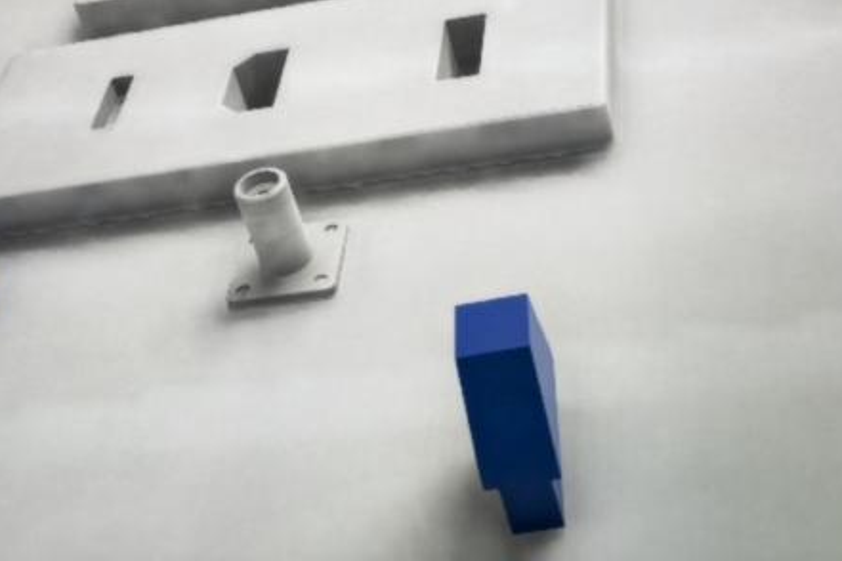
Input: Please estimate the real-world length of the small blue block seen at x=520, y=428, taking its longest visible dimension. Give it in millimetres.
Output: 29
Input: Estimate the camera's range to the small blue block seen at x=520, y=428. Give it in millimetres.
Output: 201
